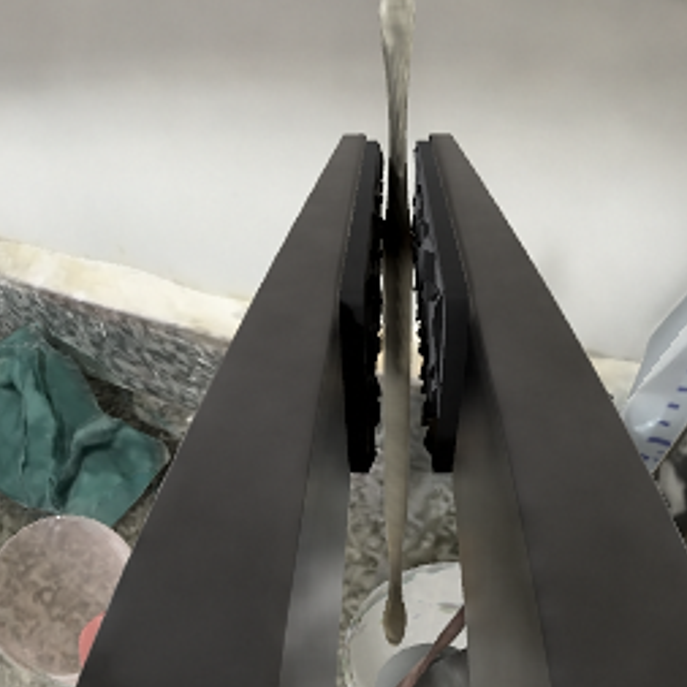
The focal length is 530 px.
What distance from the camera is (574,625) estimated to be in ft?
0.062

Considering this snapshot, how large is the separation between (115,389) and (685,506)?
0.361 meters

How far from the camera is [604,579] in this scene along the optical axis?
0.067ft

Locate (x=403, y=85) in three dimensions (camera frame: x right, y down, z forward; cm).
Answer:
(1.0, -4.3, 8.1)

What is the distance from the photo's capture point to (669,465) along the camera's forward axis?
11.9cm

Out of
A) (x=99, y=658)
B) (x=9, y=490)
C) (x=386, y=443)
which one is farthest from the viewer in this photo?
(x=9, y=490)

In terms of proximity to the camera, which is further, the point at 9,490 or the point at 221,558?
the point at 9,490

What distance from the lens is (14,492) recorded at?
11.34 inches

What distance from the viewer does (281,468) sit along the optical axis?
0.090 feet

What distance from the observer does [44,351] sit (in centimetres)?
32.5

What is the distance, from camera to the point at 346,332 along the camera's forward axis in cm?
4.4

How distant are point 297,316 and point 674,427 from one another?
0.210 m

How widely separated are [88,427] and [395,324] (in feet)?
0.884

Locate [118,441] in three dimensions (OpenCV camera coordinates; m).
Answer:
(-0.137, 0.063, 0.305)

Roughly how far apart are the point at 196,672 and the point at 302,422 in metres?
0.015

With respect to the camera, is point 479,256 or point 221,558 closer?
point 221,558

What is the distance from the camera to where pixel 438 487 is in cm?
30.6
